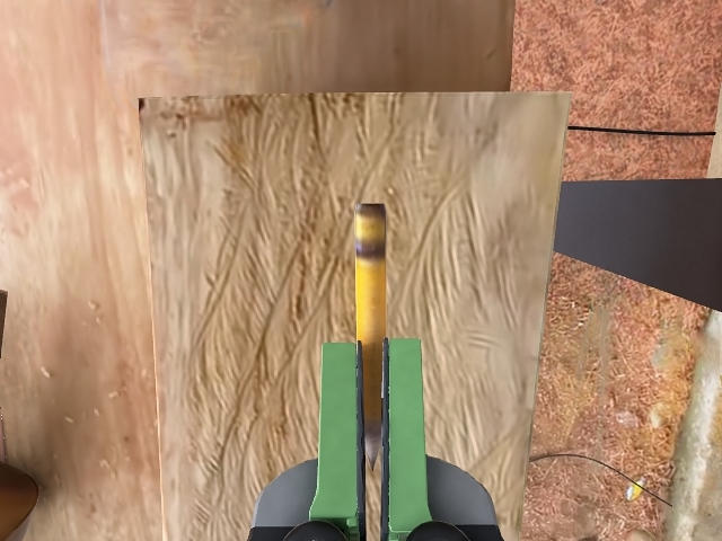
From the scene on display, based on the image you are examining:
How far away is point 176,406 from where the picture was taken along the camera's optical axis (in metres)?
0.218

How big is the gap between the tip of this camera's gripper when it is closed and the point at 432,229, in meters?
0.103

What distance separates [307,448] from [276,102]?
161 millimetres

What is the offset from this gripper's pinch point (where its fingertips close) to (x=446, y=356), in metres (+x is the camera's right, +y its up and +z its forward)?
(0.037, -0.015, 0.099)

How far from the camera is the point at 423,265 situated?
203 mm

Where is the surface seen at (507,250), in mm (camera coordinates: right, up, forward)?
(65, 9, 201)

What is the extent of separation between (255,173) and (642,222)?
1.547 ft

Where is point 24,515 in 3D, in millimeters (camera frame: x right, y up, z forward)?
(-195, -142, 262)

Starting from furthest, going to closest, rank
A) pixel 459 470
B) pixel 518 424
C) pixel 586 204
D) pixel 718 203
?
pixel 586 204 > pixel 718 203 > pixel 518 424 > pixel 459 470

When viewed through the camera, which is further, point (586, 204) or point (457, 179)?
point (586, 204)

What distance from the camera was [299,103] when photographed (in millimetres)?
191

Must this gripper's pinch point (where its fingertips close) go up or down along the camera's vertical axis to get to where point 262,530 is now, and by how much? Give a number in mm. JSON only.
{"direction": "down", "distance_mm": 19}

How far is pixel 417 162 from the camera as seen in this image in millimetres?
195

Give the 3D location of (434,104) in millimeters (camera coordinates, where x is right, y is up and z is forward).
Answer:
(31, 70, 190)

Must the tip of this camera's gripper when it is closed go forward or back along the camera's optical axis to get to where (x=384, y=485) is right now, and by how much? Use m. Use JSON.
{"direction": "back", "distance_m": 0.032}

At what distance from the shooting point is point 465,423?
21.7cm

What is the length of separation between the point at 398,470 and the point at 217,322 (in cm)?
14.9

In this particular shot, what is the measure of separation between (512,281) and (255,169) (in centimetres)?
12.4

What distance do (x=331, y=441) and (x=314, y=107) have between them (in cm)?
14.8

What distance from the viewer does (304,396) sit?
21.6 cm

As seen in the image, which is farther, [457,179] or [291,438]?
[291,438]

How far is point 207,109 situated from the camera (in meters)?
0.193

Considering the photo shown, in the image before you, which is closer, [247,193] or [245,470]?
[247,193]

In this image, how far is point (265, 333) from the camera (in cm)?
21.0

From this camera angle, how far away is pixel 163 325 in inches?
8.30

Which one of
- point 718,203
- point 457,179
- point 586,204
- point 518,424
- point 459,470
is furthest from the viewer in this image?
point 586,204

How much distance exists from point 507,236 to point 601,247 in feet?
1.523
